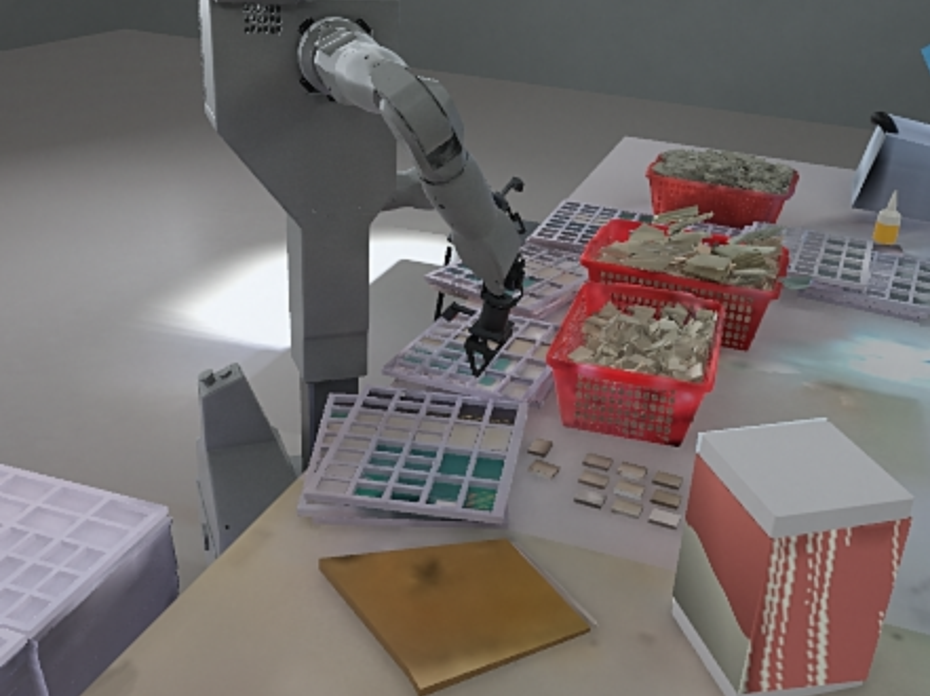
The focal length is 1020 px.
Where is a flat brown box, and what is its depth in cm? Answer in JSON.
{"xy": [467, 625], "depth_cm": 155.1}
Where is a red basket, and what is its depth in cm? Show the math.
Pixel: (758, 306)
Opposite edges: (584, 267), (771, 300)
Size in pixels = √((771 − 584)² + (300 − 267)²) = 190 px
Physical size ≈ 47.0 cm
Depth = focal length × physical size / size in pixels = 1020 × 47.0 / 190 = 252.3 cm
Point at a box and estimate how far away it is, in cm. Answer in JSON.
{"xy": [783, 522], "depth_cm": 131.9}
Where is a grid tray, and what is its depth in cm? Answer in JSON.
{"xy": [918, 281], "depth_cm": 302.6}
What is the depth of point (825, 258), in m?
3.044
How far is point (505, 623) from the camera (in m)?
1.565
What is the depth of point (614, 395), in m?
2.077
